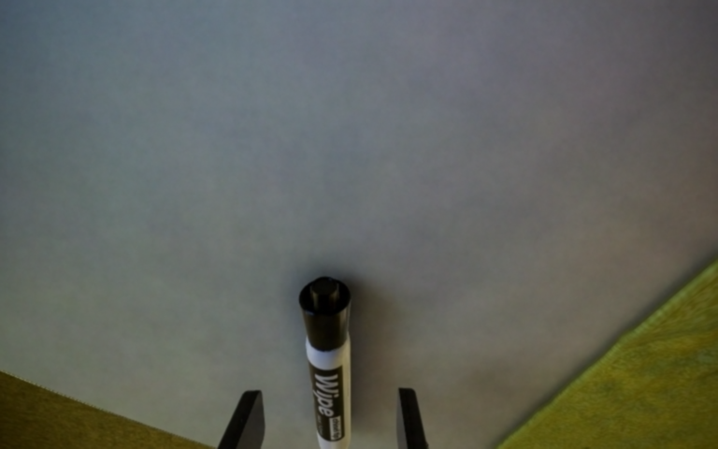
Question: how about the dry-erase marker seen at (332, 374), is it farther than 30cm from the camera
Reply YES or NO.
Answer: NO

Question: From the camera, how far is the spot at (341, 124) in cm? Number only.
Answer: 9.4

Question: closer to camera: the spot at (323, 387) or the spot at (25, 151)?
Answer: spot at (25, 151)

Question: how far away is the spot at (172, 4) from the camera in this shot
Measure in cm. Number only.
Answer: 7.8

